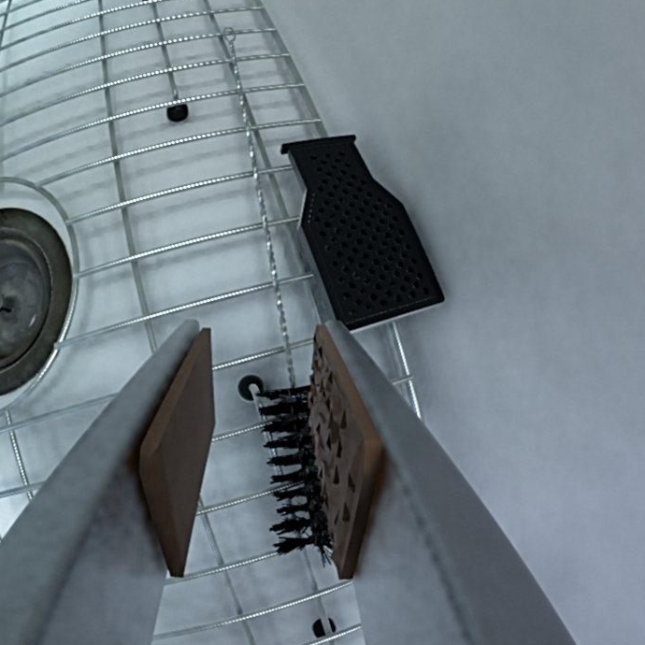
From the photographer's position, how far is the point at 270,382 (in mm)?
177

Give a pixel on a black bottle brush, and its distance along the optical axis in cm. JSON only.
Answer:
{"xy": [294, 422], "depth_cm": 14.0}

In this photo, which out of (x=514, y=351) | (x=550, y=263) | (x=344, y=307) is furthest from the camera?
(x=344, y=307)

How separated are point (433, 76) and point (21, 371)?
23.0 centimetres

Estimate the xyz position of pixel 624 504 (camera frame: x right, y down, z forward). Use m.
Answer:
(0.099, 0.052, 0.089)

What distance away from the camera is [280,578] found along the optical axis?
16.2 centimetres

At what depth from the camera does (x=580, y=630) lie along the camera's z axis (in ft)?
0.33

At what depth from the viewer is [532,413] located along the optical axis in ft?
0.43

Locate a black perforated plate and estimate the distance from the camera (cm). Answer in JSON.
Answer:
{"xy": [336, 223], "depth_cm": 16.4}

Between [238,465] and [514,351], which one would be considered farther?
[238,465]

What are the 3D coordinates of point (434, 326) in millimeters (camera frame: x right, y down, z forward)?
(54, 1, 184)

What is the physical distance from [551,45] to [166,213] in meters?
0.18

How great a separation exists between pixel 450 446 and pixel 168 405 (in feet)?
0.56

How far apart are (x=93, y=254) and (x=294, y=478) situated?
0.468ft

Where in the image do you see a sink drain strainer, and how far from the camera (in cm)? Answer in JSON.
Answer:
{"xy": [9, 281], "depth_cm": 18.0}

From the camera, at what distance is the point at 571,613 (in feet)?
0.35

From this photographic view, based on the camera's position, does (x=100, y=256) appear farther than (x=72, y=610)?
Yes

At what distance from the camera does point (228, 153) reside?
0.628 ft

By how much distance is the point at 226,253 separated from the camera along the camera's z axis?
183 mm

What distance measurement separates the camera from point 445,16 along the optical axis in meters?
0.11
